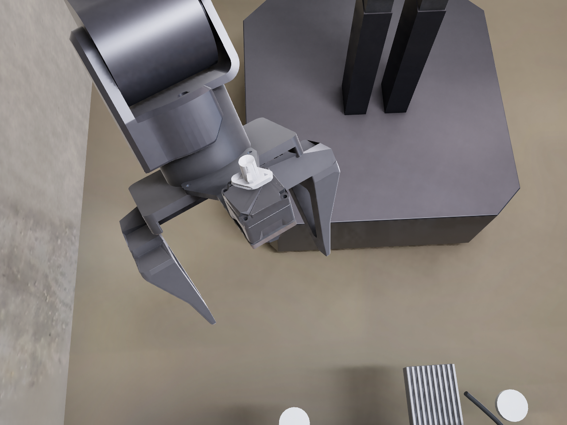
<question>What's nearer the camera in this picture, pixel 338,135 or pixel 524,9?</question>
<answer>Pixel 338,135.</answer>
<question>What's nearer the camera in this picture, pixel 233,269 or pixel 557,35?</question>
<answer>Pixel 233,269.</answer>
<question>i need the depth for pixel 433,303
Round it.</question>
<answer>I'd estimate 1.4 m.</answer>
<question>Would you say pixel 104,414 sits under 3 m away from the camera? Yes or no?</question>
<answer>yes</answer>
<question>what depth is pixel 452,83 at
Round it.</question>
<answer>It's roughly 1.3 m from the lens.</answer>
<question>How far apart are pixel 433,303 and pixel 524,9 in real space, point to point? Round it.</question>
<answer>My estimate is 1.0 m.</answer>
